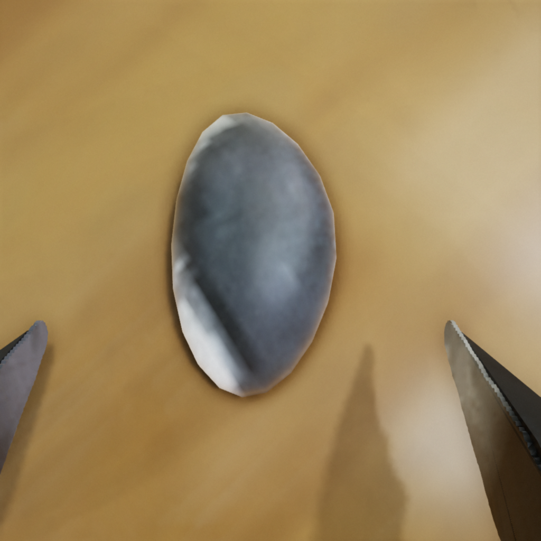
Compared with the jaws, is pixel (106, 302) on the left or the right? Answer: left
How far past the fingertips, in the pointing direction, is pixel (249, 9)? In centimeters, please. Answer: 9 centimeters
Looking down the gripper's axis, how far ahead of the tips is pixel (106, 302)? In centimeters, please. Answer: 3 centimeters
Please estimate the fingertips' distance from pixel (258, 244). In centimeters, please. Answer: 2 centimeters
